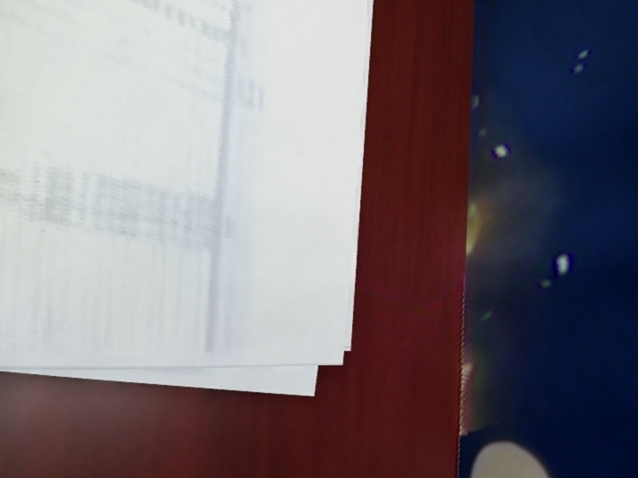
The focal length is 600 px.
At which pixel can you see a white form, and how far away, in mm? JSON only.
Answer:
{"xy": [265, 378], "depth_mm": 234}

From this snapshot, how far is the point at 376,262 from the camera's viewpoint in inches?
11.80

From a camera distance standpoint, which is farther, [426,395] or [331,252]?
[426,395]

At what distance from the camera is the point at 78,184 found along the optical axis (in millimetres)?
176

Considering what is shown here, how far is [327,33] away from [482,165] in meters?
0.146

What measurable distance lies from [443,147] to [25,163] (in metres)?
0.243

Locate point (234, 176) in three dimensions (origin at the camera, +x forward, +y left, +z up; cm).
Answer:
(22.3, 3.2, 2.3)

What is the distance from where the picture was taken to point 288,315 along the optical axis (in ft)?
0.796

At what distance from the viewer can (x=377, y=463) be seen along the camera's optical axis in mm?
296

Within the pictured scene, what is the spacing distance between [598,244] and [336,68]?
16.6cm

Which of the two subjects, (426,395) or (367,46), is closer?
(367,46)

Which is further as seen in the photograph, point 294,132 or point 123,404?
point 294,132

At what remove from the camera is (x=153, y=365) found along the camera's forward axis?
0.637ft

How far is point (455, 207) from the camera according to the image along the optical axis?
1.177ft

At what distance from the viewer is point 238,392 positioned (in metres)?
0.231

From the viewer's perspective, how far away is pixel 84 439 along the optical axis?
183 millimetres

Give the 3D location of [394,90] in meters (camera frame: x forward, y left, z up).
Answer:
(0.315, -0.039, 0.077)

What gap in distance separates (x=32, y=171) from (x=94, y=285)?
39 mm
